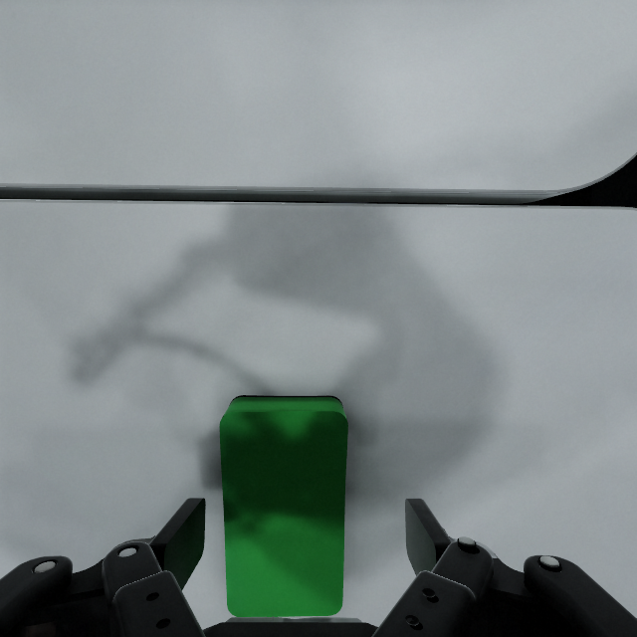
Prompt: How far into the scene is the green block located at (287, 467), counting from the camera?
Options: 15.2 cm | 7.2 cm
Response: 15.2 cm

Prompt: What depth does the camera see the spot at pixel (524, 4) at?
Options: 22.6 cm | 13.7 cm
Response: 13.7 cm

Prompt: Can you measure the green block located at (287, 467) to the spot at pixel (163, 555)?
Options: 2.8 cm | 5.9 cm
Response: 5.9 cm

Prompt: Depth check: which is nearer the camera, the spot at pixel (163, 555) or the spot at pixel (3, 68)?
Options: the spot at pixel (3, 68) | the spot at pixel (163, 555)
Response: the spot at pixel (163, 555)

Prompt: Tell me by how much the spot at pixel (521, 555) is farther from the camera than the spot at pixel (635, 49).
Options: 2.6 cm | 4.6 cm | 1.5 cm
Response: 4.6 cm

